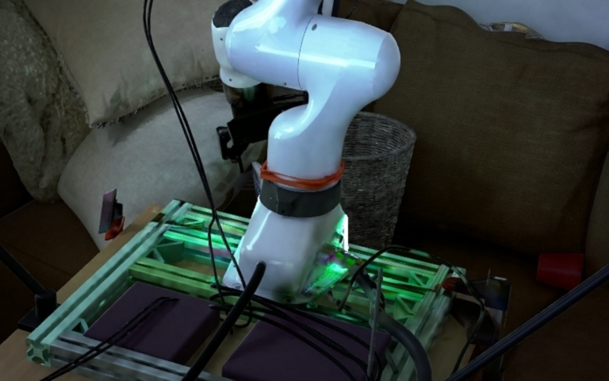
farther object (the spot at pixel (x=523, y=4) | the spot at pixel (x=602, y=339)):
spot at pixel (x=523, y=4)
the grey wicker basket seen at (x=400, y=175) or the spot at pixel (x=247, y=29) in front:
spot at pixel (x=247, y=29)
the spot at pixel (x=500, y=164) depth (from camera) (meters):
2.46
